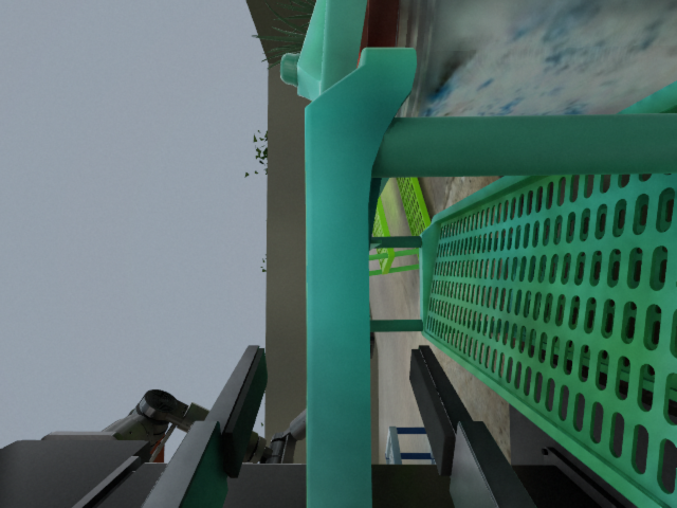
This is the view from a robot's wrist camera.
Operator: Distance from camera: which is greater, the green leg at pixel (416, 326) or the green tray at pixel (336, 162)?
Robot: The green leg
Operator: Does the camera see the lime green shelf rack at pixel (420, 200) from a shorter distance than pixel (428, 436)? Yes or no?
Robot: No
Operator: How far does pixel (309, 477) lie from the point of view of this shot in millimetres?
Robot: Around 118 mm
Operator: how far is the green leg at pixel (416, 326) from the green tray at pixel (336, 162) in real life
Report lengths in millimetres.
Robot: Around 569 mm
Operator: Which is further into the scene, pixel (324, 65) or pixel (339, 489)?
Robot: Pixel (324, 65)
